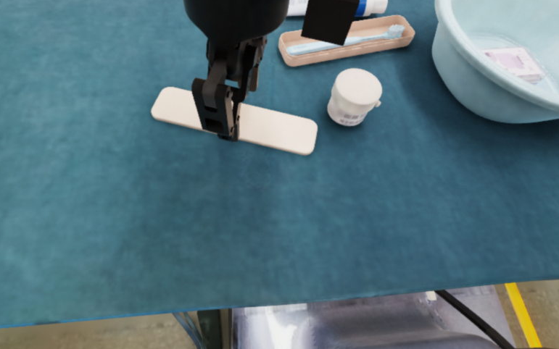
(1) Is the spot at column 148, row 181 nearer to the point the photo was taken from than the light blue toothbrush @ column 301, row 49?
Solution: yes
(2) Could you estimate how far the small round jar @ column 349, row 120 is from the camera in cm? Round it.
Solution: about 34 centimeters
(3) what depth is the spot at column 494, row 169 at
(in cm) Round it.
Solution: about 35 centimeters
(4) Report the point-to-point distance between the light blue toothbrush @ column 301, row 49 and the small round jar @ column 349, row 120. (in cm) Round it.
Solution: about 13 centimeters
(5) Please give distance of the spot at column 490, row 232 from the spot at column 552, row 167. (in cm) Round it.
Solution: about 14 centimeters
